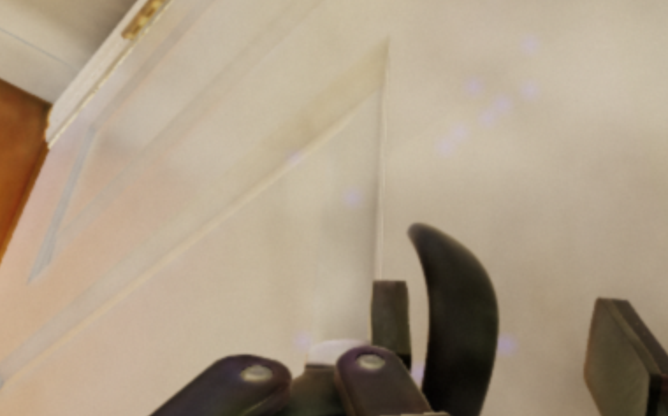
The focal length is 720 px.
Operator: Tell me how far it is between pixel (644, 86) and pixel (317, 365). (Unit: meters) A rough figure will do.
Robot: 0.16 m.
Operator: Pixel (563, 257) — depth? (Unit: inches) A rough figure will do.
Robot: 9 in.
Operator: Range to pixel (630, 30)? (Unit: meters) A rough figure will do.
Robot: 0.24 m.
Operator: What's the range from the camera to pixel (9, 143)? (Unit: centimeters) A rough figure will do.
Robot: 116 cm.
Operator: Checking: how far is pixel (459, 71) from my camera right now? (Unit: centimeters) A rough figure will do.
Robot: 32 cm.
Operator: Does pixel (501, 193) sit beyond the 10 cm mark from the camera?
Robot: Yes.
